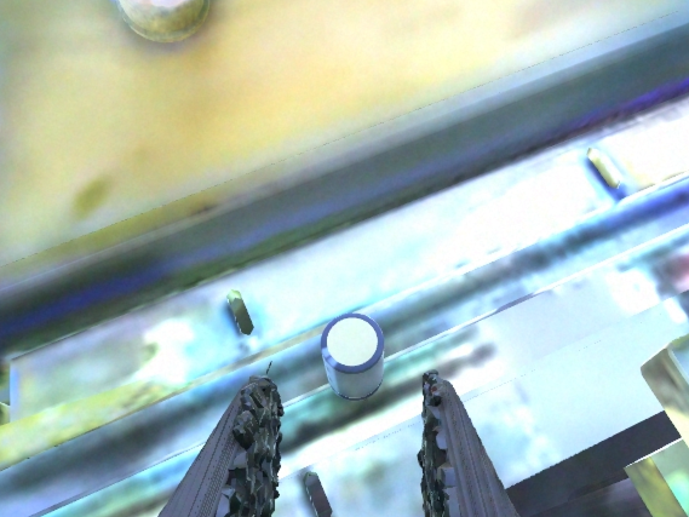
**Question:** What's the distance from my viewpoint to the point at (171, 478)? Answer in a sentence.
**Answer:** Measured from the camera, the point at (171, 478) is 151 millimetres away.

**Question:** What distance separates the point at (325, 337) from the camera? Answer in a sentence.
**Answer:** The distance from the camera to the point at (325, 337) is 138 millimetres.

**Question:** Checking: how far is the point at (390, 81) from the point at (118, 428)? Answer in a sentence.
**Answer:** The direct distance between the point at (390, 81) and the point at (118, 428) works out to 108 millimetres.

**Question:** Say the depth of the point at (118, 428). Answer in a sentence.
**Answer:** The estimated depth of the point at (118, 428) from the camera is 157 millimetres.

